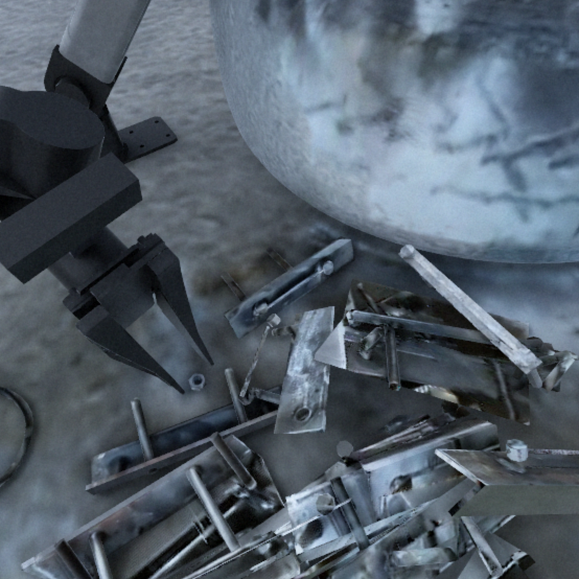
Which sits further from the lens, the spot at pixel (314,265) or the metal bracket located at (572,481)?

the spot at pixel (314,265)

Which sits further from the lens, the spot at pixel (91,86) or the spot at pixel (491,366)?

the spot at pixel (91,86)

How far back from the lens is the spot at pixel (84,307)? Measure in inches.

10.6 inches

